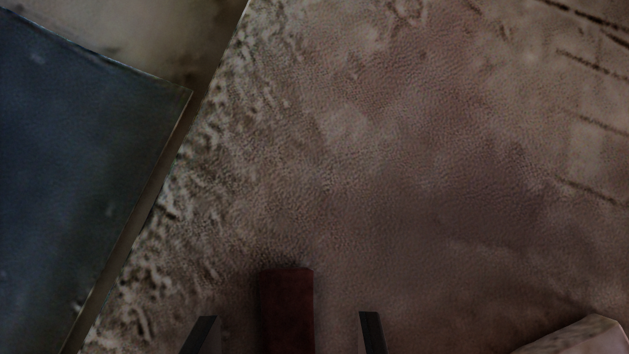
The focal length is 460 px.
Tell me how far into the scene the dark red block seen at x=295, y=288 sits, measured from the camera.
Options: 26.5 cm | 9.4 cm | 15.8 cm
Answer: 15.8 cm
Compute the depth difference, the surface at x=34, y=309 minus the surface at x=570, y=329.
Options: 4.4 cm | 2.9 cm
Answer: 2.9 cm
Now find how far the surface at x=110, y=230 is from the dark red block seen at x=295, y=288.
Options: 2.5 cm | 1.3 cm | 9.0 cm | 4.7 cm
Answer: 9.0 cm
